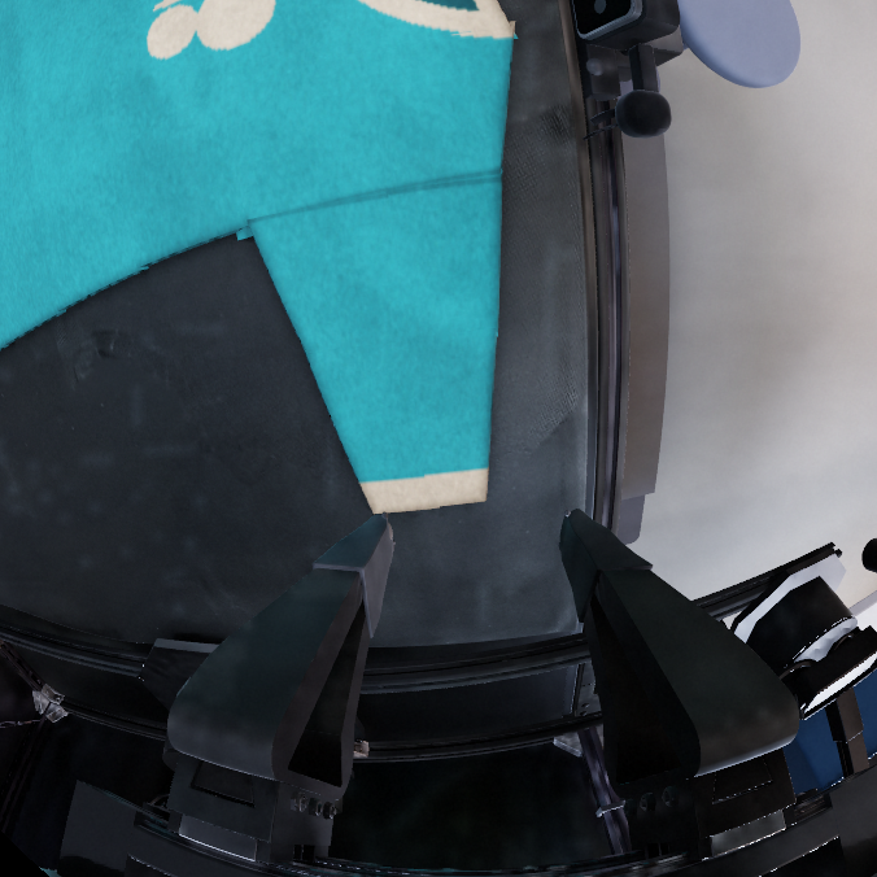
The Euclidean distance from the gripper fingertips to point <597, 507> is 18.3 centimeters.
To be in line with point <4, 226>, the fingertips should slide 28.3 centimeters to the left.
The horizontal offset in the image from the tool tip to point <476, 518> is 0.2 centimeters to the right.
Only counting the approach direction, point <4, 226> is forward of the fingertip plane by 10.1 centimeters.
